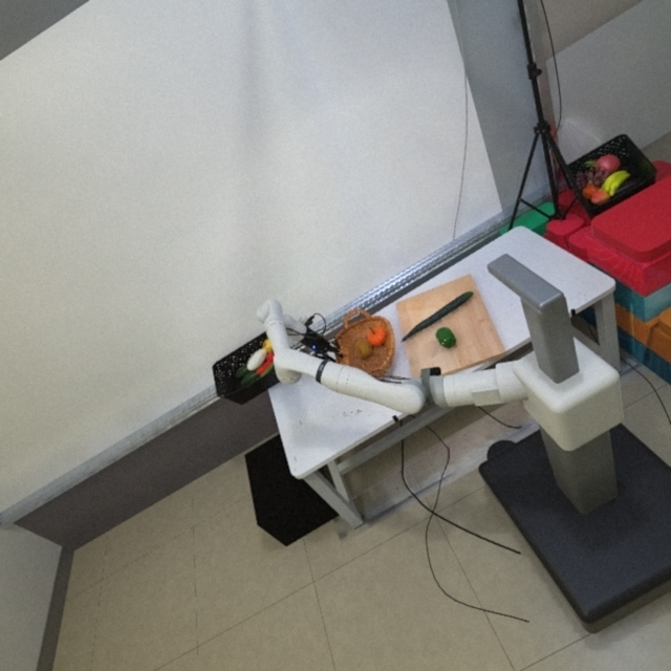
**distance from camera to the toy fruit at [614, 182]?**
Roughly 1.98 meters

**How distant is pixel [152, 619] from the toy fruit at [614, 182]?**
Roughly 2.93 meters

**Determine whether pixel [152, 619] is positioned farther from the camera than the black stand at [533, 72]. Reply YES or NO.**
YES

**Along the optical axis, what's the offset from pixel [631, 541] to pixel [513, 0]?**
Roughly 0.36 meters

**Which of pixel [652, 655] and pixel [642, 116] is at the greater distance from the camera?**
Pixel [642, 116]

**What distance is the dark green cucumber at [419, 326] from the camera at?**
Roughly 1.93 meters

**Estimate the distance from the camera to pixel [586, 631].**
Roughly 1.51 meters

**What's the camera depth reading for pixel [503, 196]?**
Roughly 2.29 meters

